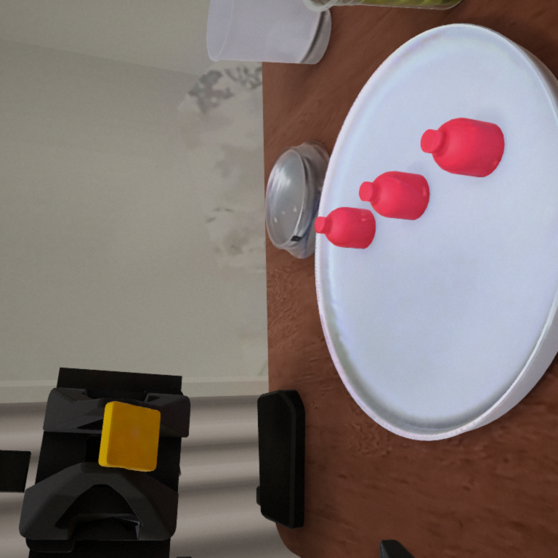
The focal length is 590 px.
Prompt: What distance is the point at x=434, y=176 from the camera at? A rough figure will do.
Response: ~35 cm.

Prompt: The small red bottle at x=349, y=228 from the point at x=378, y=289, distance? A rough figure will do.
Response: ~5 cm.

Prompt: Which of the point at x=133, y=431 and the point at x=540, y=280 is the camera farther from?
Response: The point at x=540, y=280.

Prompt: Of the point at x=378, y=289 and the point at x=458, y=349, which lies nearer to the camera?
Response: The point at x=458, y=349.

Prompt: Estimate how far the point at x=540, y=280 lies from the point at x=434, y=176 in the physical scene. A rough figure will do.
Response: ~10 cm.

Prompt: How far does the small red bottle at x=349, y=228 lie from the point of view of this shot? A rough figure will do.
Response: ~39 cm.

